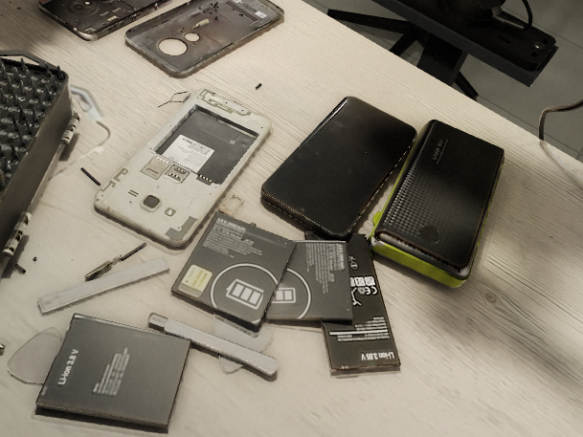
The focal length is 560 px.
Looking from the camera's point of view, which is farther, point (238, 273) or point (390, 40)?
point (390, 40)

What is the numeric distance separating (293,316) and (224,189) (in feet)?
0.362

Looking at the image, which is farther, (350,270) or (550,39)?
(550,39)

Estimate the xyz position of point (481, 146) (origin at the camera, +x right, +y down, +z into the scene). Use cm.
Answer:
(15.7, -5.9, 46.1)

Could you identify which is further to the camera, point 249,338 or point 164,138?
point 164,138

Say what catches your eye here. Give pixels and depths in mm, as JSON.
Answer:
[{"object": "grey phone back cover", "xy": [257, 14], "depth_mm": 556}, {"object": "white open phone", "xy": [191, 150], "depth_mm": 428}, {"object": "dark grey battery", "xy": [313, 261], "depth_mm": 381}]

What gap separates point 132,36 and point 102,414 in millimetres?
339

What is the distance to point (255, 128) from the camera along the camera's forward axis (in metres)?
0.449

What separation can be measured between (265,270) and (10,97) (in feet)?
0.688

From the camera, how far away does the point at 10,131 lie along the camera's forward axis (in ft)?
1.174

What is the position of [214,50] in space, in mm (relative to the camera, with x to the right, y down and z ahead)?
(-70, -155, 509)

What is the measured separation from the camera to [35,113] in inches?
14.24

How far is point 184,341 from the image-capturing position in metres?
0.332

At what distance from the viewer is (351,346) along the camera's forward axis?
0.352m

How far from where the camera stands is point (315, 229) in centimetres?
39.8

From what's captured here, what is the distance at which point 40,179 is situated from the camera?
1.232ft

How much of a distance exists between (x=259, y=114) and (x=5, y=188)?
0.208m

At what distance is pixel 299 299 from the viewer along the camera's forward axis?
1.190 feet
